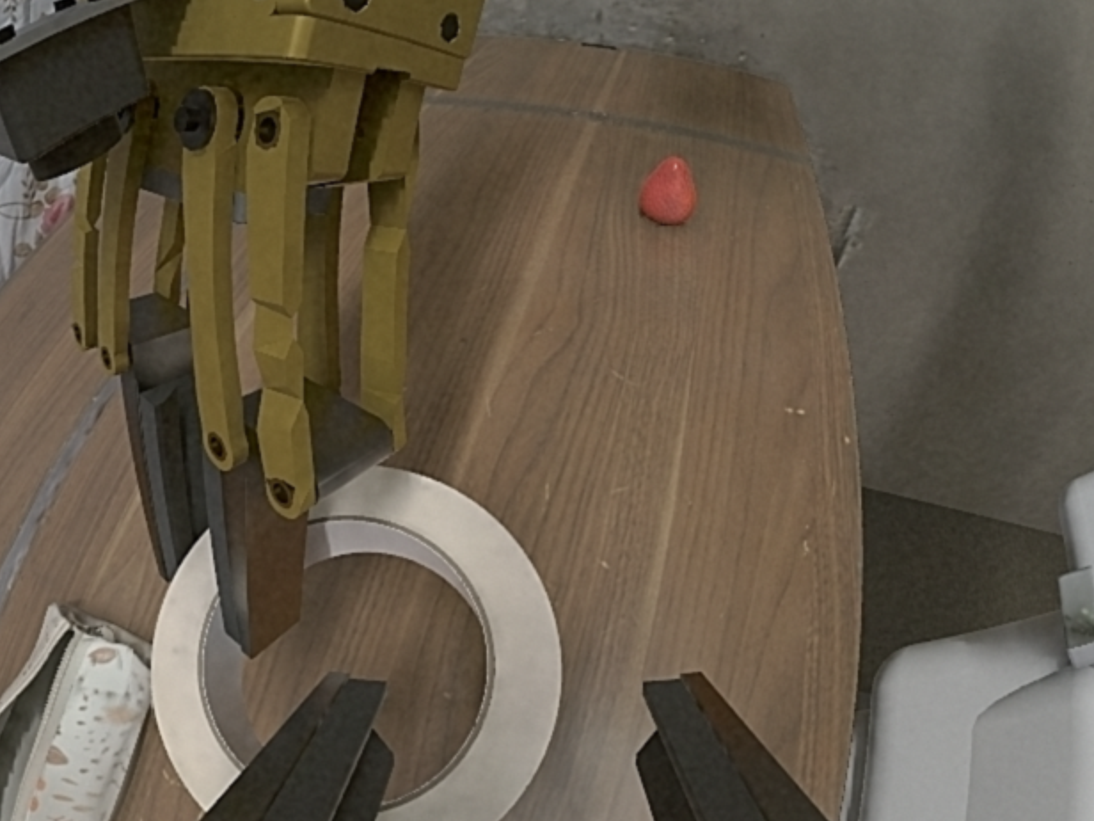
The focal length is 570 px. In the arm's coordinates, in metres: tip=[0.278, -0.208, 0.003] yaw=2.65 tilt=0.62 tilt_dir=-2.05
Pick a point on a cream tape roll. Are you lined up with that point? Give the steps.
Cream tape roll: pixel (352, 521)
Spot straight below the gripper: (516, 727)
Error right in the picture ~ -0.046 m
Error up in the picture ~ 0.054 m
Picture right, in the arm's axes = (cos(yaw), sin(yaw)) = (cos(2.65), sin(2.65)) = (-0.882, 0.472)
Picture up, in the arm's axes = (-sin(yaw), cos(yaw)) = (-0.472, -0.882)
Move = error right * picture right + error up * picture up = -0.046 * (-0.882, 0.472) + 0.054 * (-0.472, -0.882) = (0.015, -0.069) m
New position = tip + move = (0.278, -0.208) + (0.015, -0.069) = (0.293, -0.277) m
Length of the move = sqrt(0.015**2 + (-0.069)**2) = 0.071 m
Lined up (within 0.02 m)? 0.071 >= 0.02, so no
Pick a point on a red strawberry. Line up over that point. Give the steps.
Red strawberry: pixel (670, 198)
Spot straight below the gripper: (516, 727)
Error right in the picture ~ 0.109 m
Error up in the picture ~ 0.334 m
Picture right, in the arm's axes = (cos(yaw), sin(yaw)) = (cos(2.65), sin(2.65)) = (-0.882, 0.472)
Picture up, in the arm's axes = (-sin(yaw), cos(yaw)) = (-0.472, -0.882)
Move = error right * picture right + error up * picture up = 0.109 * (-0.882, 0.472) + 0.334 * (-0.472, -0.882) = (-0.254, -0.243) m
New position = tip + move = (0.278, -0.208) + (-0.254, -0.243) = (0.024, -0.451) m
Length of the move = sqrt((-0.254)**2 + (-0.243)**2) = 0.352 m
Lined up before the move (within 0.02 m)? 0.352 >= 0.02, so no
